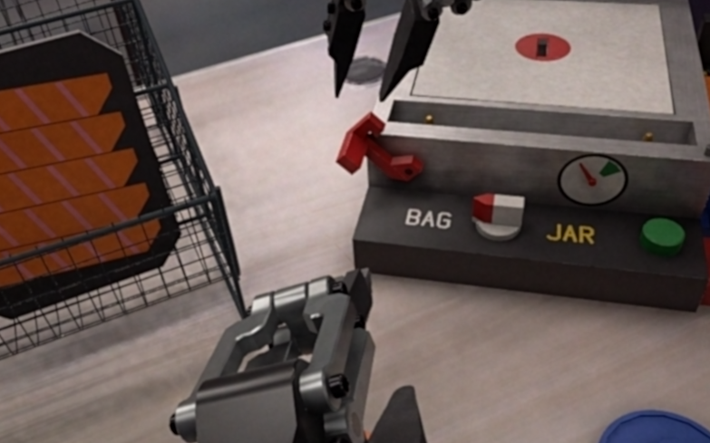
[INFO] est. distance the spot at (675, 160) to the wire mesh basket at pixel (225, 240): 27.2 centimetres
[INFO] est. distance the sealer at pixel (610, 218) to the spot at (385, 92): 18.7 centimetres
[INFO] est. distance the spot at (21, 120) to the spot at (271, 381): 29.5 centimetres
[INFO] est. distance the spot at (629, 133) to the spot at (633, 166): 4.0 centimetres
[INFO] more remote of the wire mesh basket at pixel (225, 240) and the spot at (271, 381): the wire mesh basket at pixel (225, 240)
